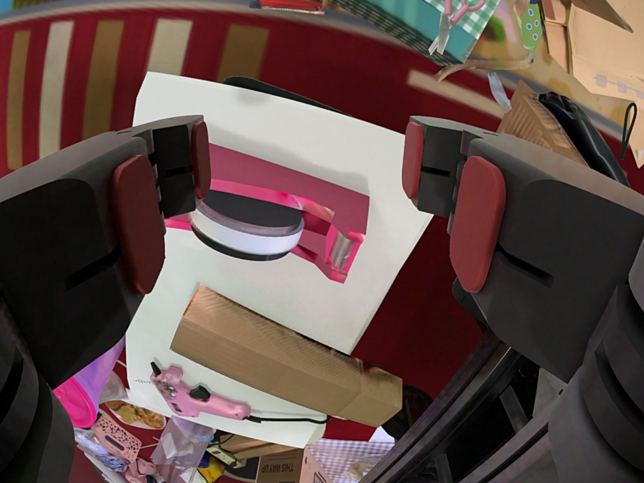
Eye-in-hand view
What distance is point (x=571, y=154) from the camera at in centimetres? Reply in plain English. Answer: The distance from the camera to point (x=571, y=154) is 42.8 cm.
What distance is the long brown cardboard container at (x=220, y=344) from the camera at in centimetres? Reply in plain English. Answer: The distance from the camera to the long brown cardboard container at (x=220, y=344) is 32.3 cm.
What distance is the pink glue gun at (x=181, y=395) from the camera at in centimetres? Reply in plain English. Answer: The distance from the camera to the pink glue gun at (x=181, y=395) is 41.0 cm.
What distance is the pink tape dispenser at (x=257, y=228) from the camera at in centimetres? Reply in plain English. Answer: The distance from the camera to the pink tape dispenser at (x=257, y=228) is 20.7 cm.
What distance is the pink scissors at (x=458, y=15) from the camera at in centimetres? Reply in plain English. Answer: The distance from the camera to the pink scissors at (x=458, y=15) is 29.9 cm.
